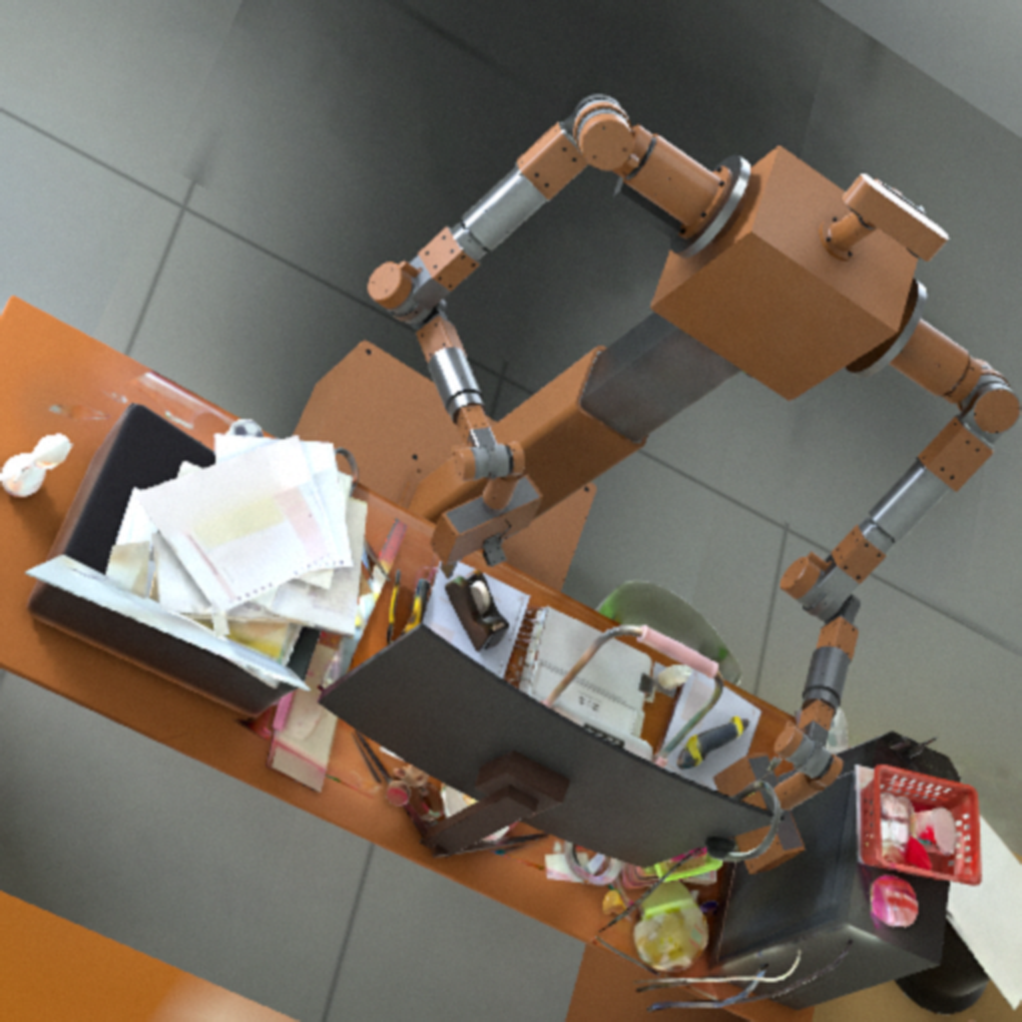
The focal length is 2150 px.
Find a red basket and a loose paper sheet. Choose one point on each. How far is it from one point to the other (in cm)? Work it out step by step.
Red basket: pixel (959, 799), depth: about 323.5 cm
Loose paper sheet: pixel (266, 506), depth: about 297.7 cm
Difference in the image plane: about 110.6 cm
Depth difference = 323.5 - 297.7 = 25.8 cm
Total distance = sqrt(difference in the image plane^2 + depth difference^2) = sqrt(110.6^2 + 25.8^2) = 113.6 cm
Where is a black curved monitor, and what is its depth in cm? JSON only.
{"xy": [450, 719], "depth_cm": 298.2}
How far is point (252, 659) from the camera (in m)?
2.860
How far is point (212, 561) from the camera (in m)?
2.905
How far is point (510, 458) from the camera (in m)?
3.034
